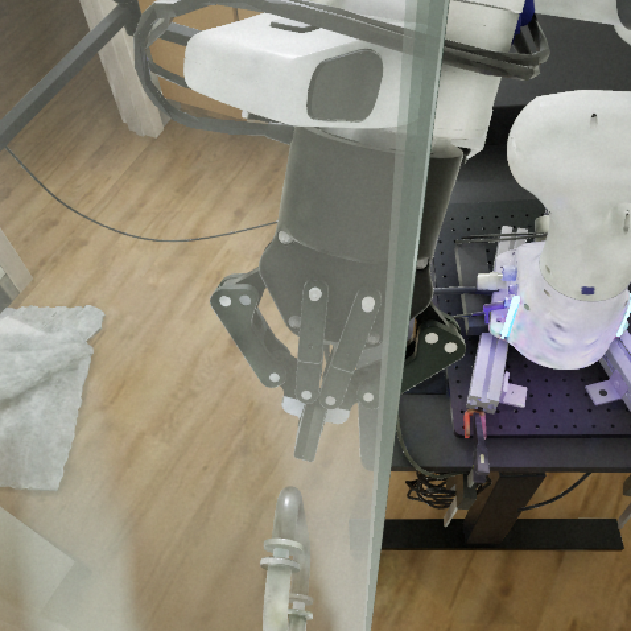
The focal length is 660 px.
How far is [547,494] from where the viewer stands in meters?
1.695

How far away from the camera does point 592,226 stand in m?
0.763

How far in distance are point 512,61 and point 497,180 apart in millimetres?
1077

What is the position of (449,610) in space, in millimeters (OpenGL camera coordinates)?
(308, -688, -1542)

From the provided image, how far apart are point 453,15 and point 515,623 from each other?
1564 millimetres

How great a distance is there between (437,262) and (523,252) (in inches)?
7.57

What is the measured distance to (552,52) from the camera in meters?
1.349

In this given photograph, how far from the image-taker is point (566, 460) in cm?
96.9

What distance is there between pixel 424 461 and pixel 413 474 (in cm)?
79.4

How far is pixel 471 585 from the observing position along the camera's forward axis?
1574 mm

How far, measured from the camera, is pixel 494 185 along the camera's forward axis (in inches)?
50.48

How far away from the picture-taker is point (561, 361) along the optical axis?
95.7 cm

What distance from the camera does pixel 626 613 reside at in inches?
60.31

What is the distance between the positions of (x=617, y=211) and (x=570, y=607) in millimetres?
1104

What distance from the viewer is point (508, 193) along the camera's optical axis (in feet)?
4.163

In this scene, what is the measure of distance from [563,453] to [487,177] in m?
0.555

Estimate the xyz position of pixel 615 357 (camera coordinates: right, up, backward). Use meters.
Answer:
(0.424, -0.062, -0.996)

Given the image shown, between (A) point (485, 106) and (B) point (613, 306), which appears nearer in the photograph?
(A) point (485, 106)

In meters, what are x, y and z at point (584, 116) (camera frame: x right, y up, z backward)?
(0.259, 0.192, -0.695)
